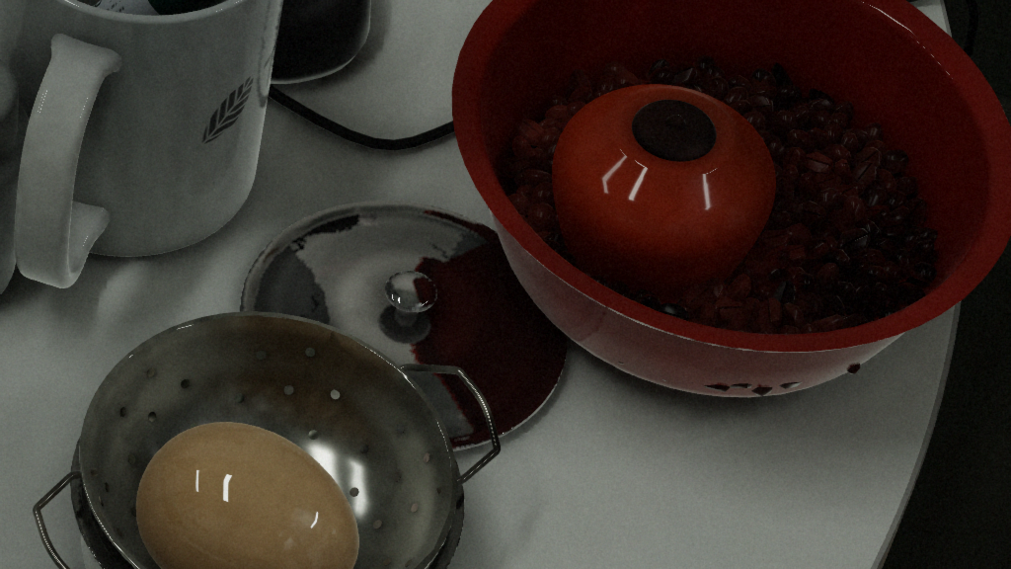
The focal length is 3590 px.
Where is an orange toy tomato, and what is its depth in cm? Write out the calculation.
Pixel: (662, 179)
Edge pixels: (557, 144), (760, 234)
Apparent size = √((760 − 557)² + (234 − 144)²) = 222 px
Real size ≈ 6.2 cm
Depth = focal length × real size / apparent size = 3590 × 6.2 / 222 = 100.3 cm
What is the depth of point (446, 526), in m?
0.927
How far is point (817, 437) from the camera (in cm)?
101.5
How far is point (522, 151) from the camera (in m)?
1.042
